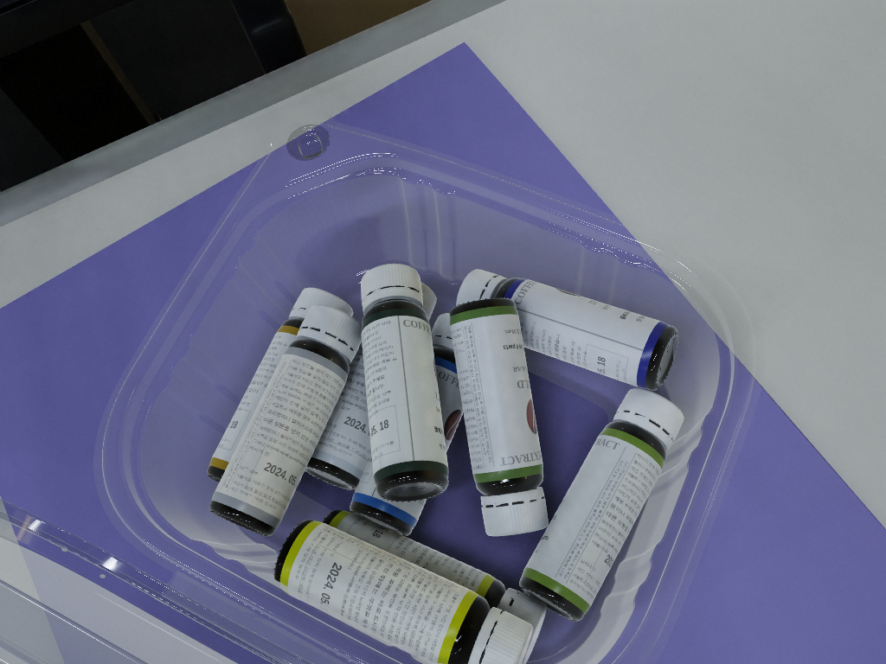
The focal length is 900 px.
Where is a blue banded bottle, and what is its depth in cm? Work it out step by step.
Pixel: (575, 329)
Edge pixels: (571, 363), (593, 300)
Apparent span = √((593 - 571)² + (363 - 300)²) = 67 px
Real span ≈ 2.3 cm
Distance from the camera = focal length × real span / apparent span = 900 × 2.3 / 67 = 30.9 cm
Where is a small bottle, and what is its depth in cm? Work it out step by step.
Pixel: (267, 469)
Edge pixels: (238, 524), (327, 345)
Apparent span = √((327 - 238)² + (524 - 345)²) = 200 px
Real span ≈ 6.4 cm
Distance from the camera = focal length × real span / apparent span = 900 × 6.4 / 200 = 28.8 cm
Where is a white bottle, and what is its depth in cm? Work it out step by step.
Pixel: (410, 602)
Edge pixels: (284, 542), (476, 638)
Apparent span = √((476 - 284)² + (638 - 542)²) = 215 px
Real span ≈ 6.4 cm
Distance from the camera = focal length × real span / apparent span = 900 × 6.4 / 215 = 26.8 cm
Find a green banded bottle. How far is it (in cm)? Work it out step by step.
Pixel: (563, 578)
Edge pixels: (562, 500), (627, 536)
Apparent span = √((627 - 562)² + (536 - 500)²) = 74 px
Real span ≈ 2.3 cm
Distance from the camera = focal length × real span / apparent span = 900 × 2.3 / 74 = 28.0 cm
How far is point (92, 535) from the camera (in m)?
0.332
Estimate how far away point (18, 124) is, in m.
1.113
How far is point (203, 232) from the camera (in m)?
0.380
